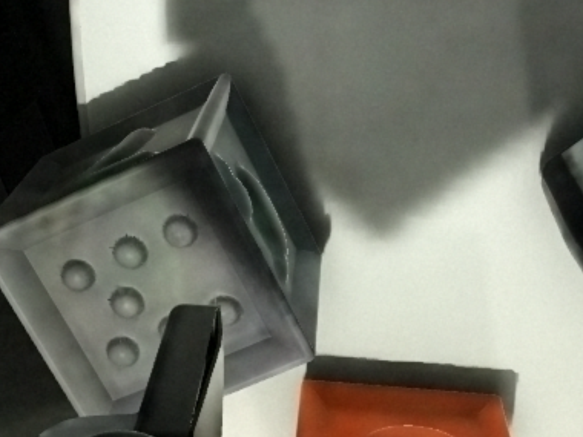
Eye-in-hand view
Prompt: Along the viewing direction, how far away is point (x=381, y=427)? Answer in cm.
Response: 28.4 cm.

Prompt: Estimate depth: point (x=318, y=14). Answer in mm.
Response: 261 mm.

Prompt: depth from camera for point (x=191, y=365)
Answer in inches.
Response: 5.3 in.

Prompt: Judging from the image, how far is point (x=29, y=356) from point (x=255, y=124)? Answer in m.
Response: 0.932 m.

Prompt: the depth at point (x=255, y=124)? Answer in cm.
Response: 27.0 cm.

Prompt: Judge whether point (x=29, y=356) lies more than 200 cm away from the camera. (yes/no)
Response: No.

